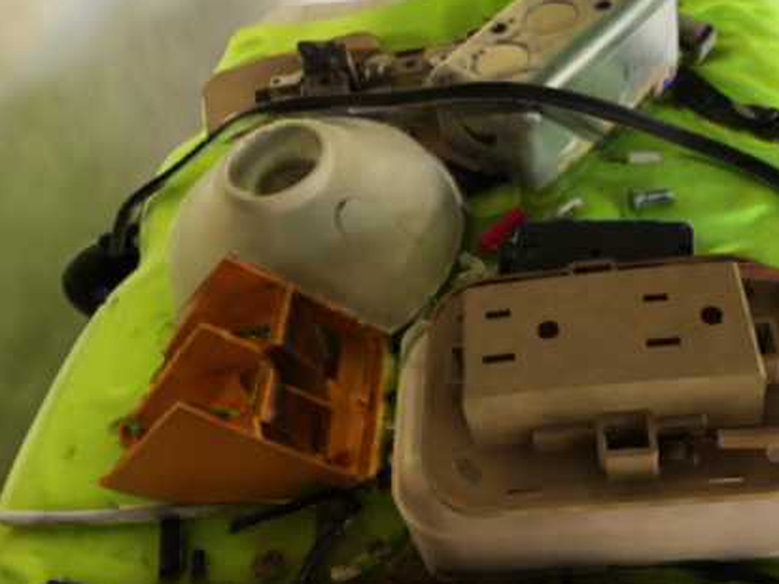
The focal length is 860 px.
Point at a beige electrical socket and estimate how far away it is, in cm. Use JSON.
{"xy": [556, 422], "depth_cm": 20.0}
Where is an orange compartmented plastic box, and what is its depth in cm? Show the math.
Position in the image: (303, 409)
Opposite edges: (159, 372), (379, 482)
Size in the image = √((379 - 159)² + (482 - 372)²) = 246 px
Actual size ≈ 7.5 cm
Depth = focal length · actual size / size in the image = 860 · 7.5 / 246 = 26.2 cm
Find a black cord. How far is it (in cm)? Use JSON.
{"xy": [87, 269], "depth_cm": 40.6}
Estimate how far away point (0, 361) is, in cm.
41.9
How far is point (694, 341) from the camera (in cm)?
19.3
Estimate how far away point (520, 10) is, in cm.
33.5
